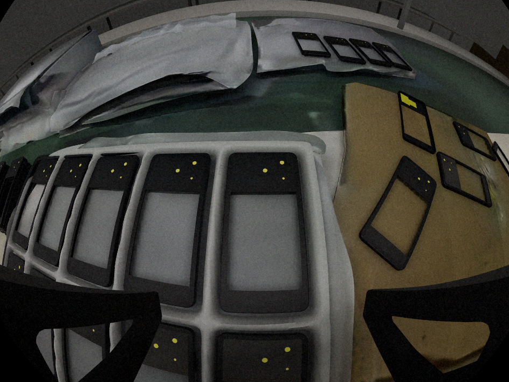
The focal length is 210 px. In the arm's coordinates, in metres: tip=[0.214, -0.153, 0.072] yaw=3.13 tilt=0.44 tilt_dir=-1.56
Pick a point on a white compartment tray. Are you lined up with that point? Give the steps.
White compartment tray: at (320, 300)
Going straight down, the gripper lands at: (261, 300)
Error right in the picture ≈ 0.048 m
Error up in the picture ≈ -0.002 m
Picture right, in the arm's axes = (cos(yaw), sin(yaw)) = (cos(3.13), sin(3.13)) = (-1.000, 0.012)
Picture up, in the arm's axes = (-sin(yaw), cos(yaw)) = (-0.012, -1.000)
Move = error right × picture right + error up × picture up = 0.048 × (-1.000, 0.012) + (-0.002) × (-0.012, -1.000) = (-0.048, 0.003) m
Goal = tip + move = (0.214, -0.153) + (-0.048, 0.003) = (0.166, -0.150) m
Distance to move = √((-0.048)² + 0.003²) = 0.048 m
Lined up (within 0.02 m)? 0.048 ≥ 0.02, so no
